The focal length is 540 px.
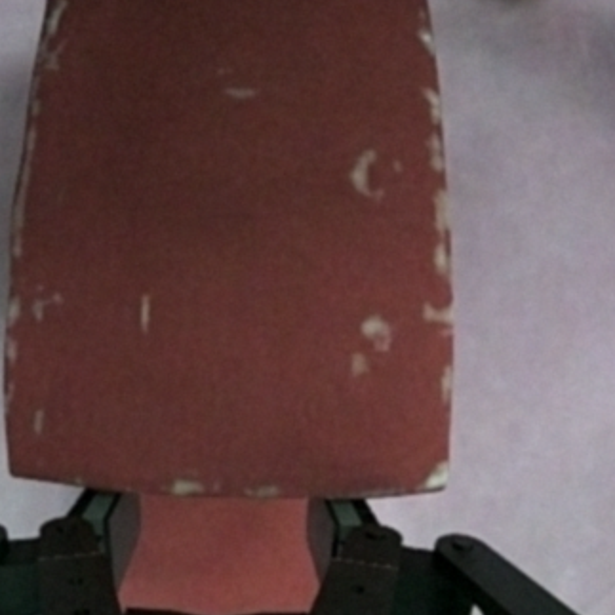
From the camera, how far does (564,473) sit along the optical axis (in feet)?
0.996

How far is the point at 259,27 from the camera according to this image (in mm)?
136

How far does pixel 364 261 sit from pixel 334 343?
2.2 centimetres

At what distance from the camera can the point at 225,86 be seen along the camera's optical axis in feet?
0.435

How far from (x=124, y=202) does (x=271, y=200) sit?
3.6 cm

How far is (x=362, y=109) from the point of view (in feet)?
0.448

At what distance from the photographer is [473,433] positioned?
298mm

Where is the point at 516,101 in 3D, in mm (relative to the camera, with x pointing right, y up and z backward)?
(146, 146, -339)

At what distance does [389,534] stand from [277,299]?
0.059 metres

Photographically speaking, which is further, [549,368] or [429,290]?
[549,368]

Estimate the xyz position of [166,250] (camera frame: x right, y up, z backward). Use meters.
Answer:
(-0.033, 0.014, -0.125)

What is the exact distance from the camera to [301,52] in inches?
5.38

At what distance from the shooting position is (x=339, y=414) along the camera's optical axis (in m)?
0.125

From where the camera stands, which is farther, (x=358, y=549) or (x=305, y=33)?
(x=305, y=33)

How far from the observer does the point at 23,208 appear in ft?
0.398

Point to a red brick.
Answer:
(231, 88)

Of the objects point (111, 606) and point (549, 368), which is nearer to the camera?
point (111, 606)
